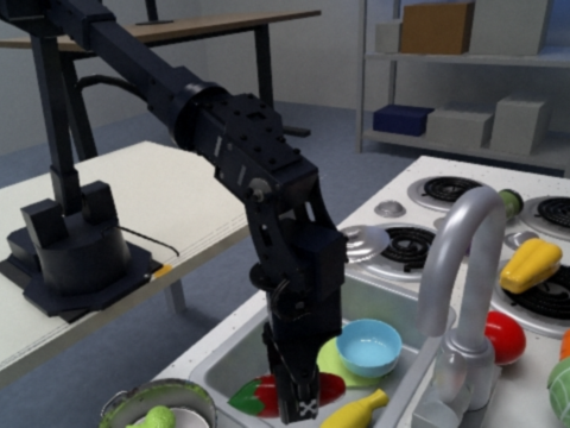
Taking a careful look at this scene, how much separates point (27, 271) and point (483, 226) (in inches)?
22.35

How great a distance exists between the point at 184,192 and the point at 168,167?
153mm

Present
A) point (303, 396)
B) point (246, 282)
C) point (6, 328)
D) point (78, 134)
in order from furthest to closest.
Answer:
point (78, 134)
point (246, 282)
point (6, 328)
point (303, 396)

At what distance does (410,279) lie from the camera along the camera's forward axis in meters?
0.552

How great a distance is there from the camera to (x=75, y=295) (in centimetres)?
52.9

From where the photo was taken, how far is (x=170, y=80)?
0.926 feet

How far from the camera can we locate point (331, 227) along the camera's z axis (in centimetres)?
27.2

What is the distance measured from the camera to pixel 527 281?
0.490 meters

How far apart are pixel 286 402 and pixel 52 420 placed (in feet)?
3.096

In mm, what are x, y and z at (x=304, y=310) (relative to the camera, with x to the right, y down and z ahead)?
(13, 62, 279)

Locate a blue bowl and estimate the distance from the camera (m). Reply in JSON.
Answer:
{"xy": [369, 338], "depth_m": 0.547}

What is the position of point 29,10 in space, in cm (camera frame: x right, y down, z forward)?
(-20.5, -16.3, 34.2)

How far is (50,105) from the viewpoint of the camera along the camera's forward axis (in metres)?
0.429

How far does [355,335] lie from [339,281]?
0.309 m

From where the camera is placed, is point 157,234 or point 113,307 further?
point 157,234

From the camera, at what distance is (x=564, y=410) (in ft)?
1.124

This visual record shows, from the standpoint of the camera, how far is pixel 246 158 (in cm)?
24.7
